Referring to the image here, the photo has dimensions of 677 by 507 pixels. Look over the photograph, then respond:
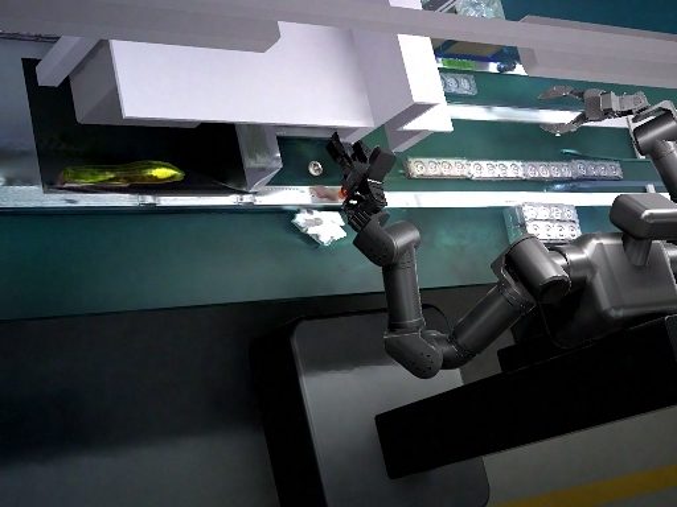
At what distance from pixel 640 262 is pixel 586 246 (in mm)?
130

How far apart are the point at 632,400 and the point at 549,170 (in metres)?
0.94

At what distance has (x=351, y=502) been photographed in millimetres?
3041

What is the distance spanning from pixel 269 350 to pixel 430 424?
1.635 ft

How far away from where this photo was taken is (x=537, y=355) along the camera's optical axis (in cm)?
265.5

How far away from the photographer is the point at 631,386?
247.2 centimetres

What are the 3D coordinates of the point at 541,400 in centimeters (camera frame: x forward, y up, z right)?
(267.9, -34.0, 46.8)

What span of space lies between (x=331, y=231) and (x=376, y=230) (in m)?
0.28

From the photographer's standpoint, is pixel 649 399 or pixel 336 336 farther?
pixel 336 336

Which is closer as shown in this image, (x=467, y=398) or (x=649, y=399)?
(x=649, y=399)

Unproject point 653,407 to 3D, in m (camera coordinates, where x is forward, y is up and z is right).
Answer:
(2.431, -0.322, 0.660)

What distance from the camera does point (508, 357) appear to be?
2.73 meters

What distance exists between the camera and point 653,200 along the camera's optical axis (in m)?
2.51

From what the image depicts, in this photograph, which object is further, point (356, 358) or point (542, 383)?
point (356, 358)

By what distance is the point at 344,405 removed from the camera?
10.255 feet

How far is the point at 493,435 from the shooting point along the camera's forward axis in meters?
2.81

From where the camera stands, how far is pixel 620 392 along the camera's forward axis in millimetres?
2495

